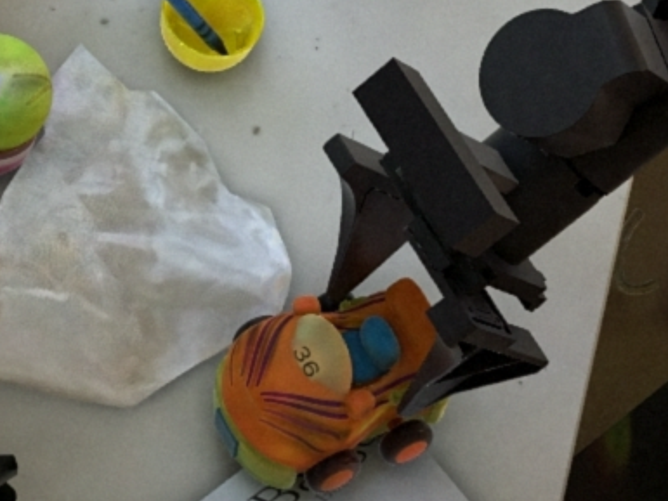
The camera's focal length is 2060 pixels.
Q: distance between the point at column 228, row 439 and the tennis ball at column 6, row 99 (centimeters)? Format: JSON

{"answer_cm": 20.7}

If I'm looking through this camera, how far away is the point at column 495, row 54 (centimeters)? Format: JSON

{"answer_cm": 89.6}

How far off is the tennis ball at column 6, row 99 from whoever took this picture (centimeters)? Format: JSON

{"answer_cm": 103.8}

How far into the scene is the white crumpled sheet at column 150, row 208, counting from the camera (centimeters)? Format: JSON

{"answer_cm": 110.0}

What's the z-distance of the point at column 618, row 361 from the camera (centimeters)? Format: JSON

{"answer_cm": 237.0}

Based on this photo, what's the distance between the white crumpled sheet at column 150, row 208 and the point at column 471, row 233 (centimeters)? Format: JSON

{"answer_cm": 26.9}

